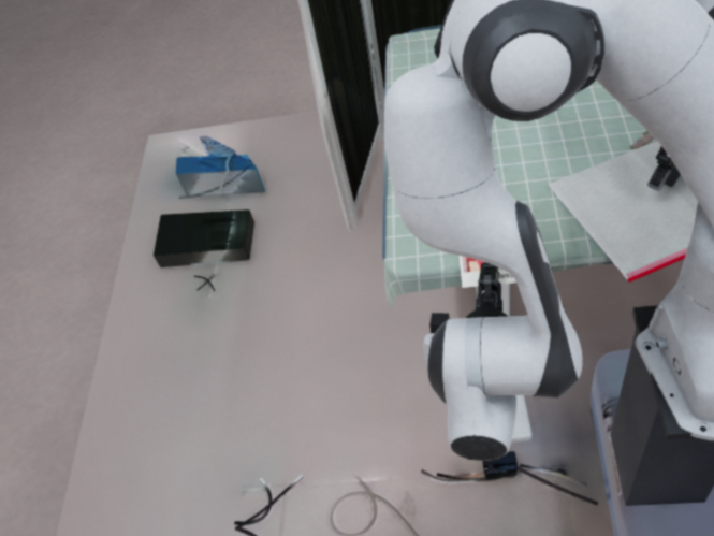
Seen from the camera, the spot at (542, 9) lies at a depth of 580 millimeters.
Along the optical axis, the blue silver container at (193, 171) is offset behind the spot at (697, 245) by 1535 millimeters.
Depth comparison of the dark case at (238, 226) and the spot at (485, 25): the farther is the dark case at (238, 226).
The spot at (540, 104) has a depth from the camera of 604 millimeters.
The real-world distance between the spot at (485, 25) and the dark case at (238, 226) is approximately 1734 millimeters.
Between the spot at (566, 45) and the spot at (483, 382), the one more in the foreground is the spot at (566, 45).
